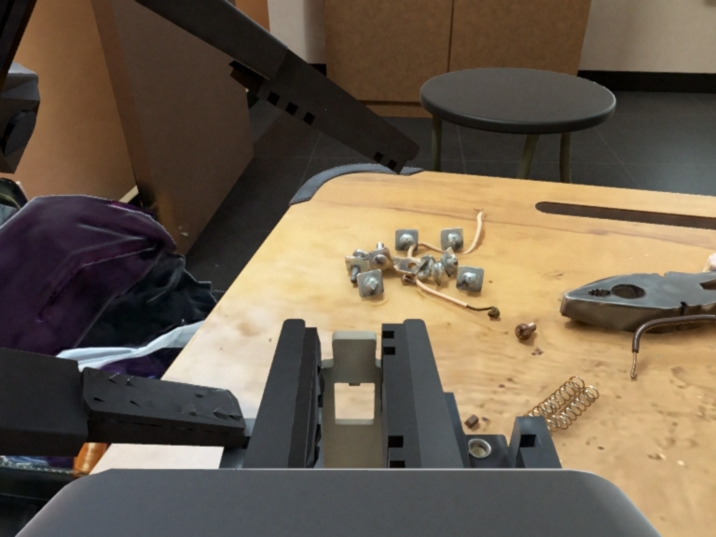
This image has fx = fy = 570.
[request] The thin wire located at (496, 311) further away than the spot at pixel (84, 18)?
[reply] No
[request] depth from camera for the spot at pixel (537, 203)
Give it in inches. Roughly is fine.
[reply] It's 15 in away.
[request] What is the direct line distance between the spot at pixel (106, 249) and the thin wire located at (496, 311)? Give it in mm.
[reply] Around 895 mm, point to point.
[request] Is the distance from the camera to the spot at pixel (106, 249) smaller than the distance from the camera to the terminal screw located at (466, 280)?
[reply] No
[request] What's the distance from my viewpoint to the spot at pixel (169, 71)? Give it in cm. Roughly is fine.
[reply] About 148 cm from the camera.
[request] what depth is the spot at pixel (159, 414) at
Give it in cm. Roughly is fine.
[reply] It's roughly 12 cm from the lens.
